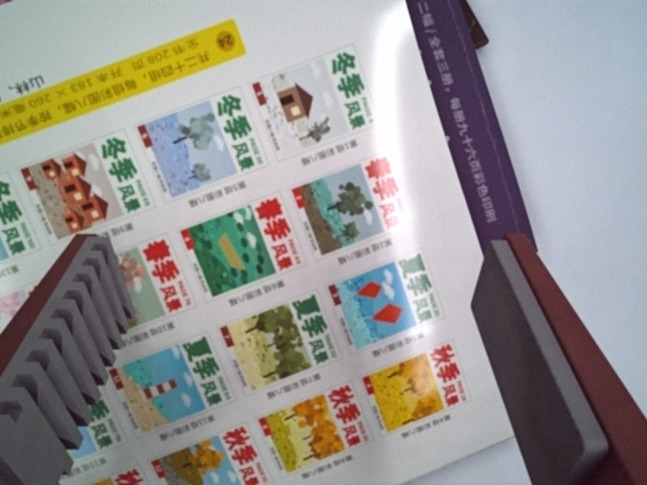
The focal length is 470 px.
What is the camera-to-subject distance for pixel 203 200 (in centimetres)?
14.0

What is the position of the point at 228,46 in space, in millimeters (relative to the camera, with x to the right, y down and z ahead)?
(-27, -56, 135)

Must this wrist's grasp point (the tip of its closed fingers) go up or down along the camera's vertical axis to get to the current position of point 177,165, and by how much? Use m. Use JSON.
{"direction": "up", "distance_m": 0.029}

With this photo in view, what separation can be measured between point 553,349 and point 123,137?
0.123 m

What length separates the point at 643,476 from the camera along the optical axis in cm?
5.3

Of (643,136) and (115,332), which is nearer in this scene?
(115,332)

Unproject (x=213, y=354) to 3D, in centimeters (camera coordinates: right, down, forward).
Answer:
(-3.4, 3.5, 14.5)

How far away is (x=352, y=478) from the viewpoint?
0.160 meters

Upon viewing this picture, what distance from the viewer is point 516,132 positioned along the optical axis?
191 millimetres

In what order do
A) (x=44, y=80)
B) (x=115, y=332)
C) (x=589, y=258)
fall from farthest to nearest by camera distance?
(x=589, y=258) > (x=44, y=80) > (x=115, y=332)

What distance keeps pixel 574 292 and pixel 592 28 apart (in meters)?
0.109

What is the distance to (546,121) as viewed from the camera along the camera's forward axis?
0.192 metres

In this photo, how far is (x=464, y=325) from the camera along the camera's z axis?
0.506ft

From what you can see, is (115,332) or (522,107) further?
(522,107)

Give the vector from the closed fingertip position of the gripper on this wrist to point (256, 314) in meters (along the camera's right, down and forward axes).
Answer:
(-0.016, 0.016, 0.052)

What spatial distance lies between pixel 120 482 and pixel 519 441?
0.418 feet

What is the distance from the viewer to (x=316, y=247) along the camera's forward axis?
0.145m

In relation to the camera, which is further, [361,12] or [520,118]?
[520,118]

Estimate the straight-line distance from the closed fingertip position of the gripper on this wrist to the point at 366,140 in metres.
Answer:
0.064

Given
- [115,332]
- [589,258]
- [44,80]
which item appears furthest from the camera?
[589,258]

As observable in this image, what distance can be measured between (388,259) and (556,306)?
2.98 inches

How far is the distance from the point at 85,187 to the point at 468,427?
0.146m

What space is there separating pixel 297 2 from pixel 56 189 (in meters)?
0.088

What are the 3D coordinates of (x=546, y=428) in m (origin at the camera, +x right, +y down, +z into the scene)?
(0.031, 0.026, 0.066)

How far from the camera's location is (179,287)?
14.2 centimetres

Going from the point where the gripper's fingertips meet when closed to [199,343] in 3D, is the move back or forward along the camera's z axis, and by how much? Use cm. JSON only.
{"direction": "forward", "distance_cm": 5.1}

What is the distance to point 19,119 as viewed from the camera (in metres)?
0.134
